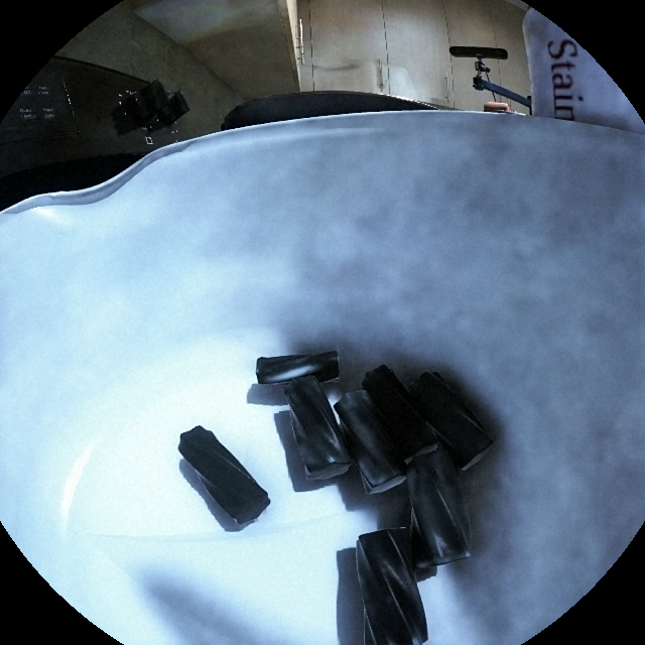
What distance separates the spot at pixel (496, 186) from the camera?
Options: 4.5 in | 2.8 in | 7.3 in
2.8 in

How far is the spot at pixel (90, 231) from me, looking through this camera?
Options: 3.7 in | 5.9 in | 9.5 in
3.7 in

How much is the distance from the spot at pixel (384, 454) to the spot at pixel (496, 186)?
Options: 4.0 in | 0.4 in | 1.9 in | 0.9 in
4.0 in

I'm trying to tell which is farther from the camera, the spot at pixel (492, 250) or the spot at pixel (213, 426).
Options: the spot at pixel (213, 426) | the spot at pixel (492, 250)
the spot at pixel (213, 426)

